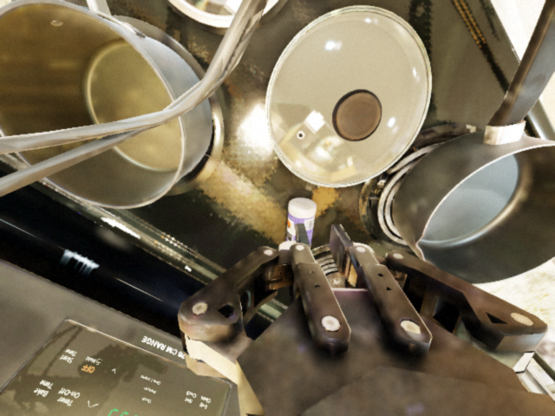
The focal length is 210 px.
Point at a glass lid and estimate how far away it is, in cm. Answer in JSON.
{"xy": [325, 104], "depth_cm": 25.2}
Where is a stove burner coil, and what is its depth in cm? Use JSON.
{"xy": [413, 155], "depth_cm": 31.8}
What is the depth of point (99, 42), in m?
0.245
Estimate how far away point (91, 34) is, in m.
0.223
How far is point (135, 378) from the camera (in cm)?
26.0
